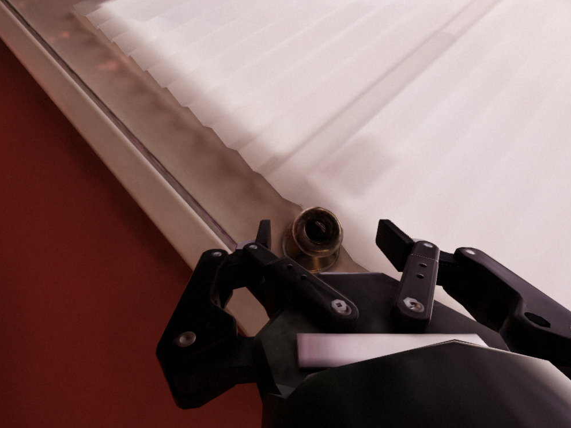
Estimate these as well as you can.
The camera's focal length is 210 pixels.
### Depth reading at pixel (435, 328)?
Depth: 7.0 centimeters.

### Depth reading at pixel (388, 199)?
Depth: 24.9 centimeters.

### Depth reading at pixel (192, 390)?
Depth: 6.5 centimeters.

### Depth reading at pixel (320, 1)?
Depth: 39.9 centimeters.

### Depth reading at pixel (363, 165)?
Depth: 26.8 centimeters.

